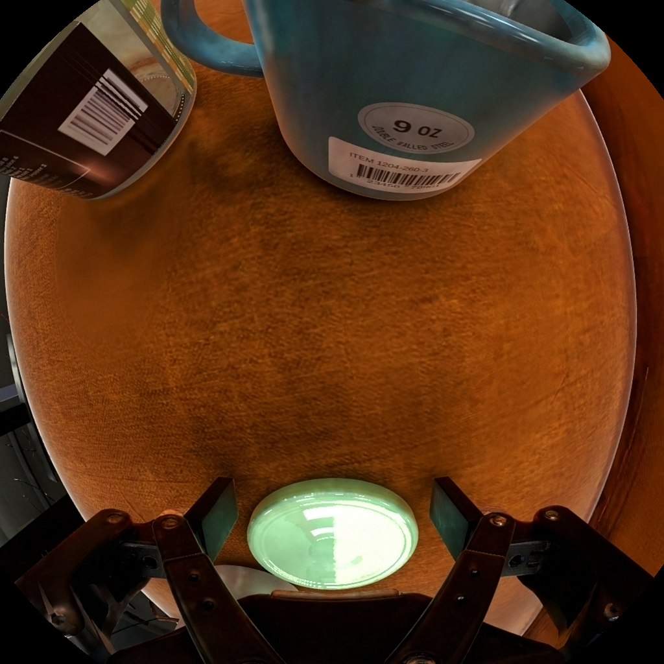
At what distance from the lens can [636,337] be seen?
122 millimetres

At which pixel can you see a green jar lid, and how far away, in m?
(315, 538), 0.104 m

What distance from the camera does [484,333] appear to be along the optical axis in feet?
0.336

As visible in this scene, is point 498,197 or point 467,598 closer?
point 467,598

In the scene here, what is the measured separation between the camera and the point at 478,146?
0.049 metres

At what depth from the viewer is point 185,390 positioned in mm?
105

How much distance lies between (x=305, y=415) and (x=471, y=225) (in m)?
0.101

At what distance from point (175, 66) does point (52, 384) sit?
180 millimetres

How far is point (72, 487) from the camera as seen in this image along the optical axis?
12.7 centimetres

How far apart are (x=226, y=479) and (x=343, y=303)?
0.286 ft

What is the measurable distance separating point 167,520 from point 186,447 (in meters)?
0.052

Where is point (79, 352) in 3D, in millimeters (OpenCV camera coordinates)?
(-132, 11, 103)

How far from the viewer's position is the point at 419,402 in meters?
0.105

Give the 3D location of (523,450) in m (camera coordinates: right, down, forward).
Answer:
(0.099, 0.061, 0.111)

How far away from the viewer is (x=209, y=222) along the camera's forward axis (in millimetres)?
96

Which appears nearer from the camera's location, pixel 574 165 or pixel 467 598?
pixel 467 598

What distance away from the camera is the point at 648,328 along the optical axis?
10.5 centimetres
